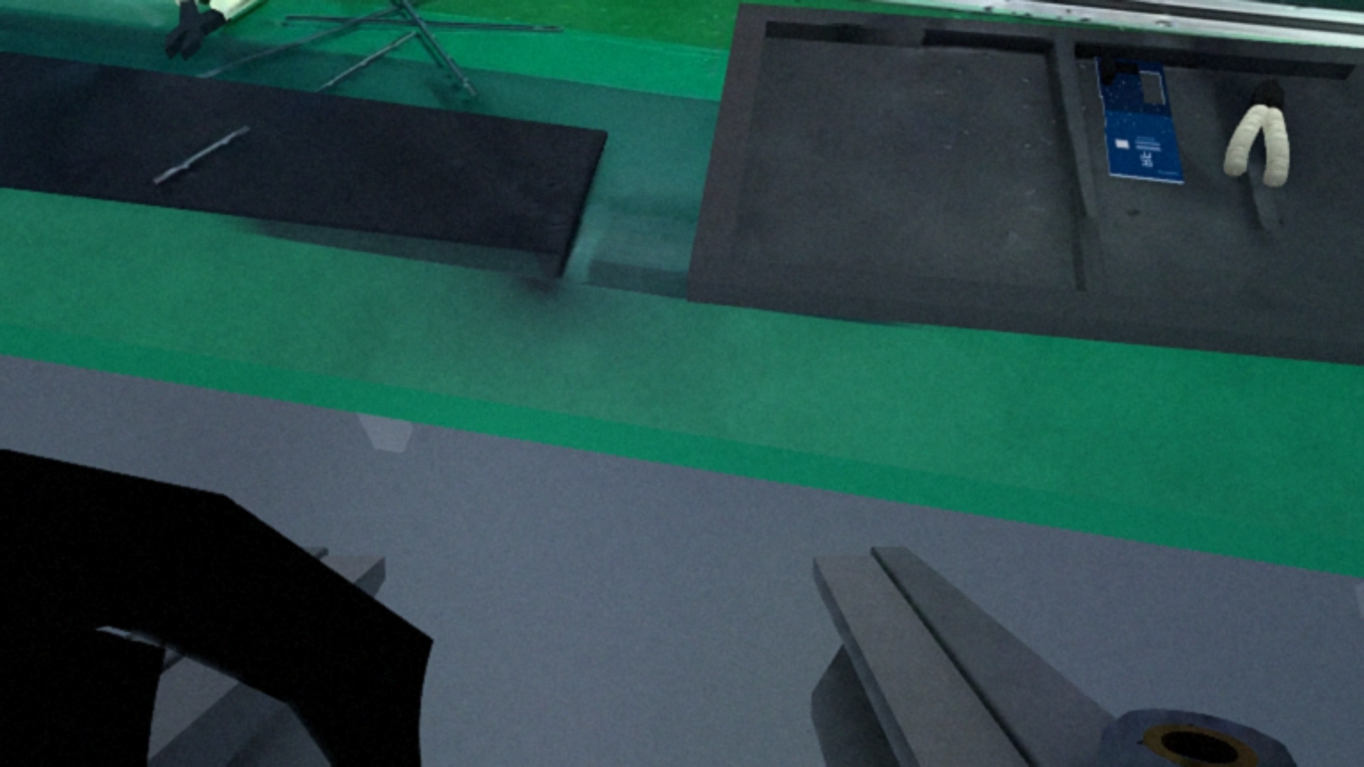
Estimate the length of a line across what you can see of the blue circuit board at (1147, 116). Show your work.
Actual span ≈ 3.9 cm
Edges: (1104, 122), (1172, 113)
Span in the image = √((1172 - 1104)² + (122 - 113)²) = 69 px
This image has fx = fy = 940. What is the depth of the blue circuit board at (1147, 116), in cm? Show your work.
Distance from the camera = focal length × actual span / span in the image = 940 × 3.9 / 69 = 53.1 cm
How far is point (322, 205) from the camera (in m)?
0.484
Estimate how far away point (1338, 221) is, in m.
0.476
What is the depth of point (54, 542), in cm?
1.7
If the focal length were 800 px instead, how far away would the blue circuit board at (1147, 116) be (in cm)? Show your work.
Distance from the camera = focal length × actual span / span in the image = 800 × 3.9 / 69 = 45.2 cm
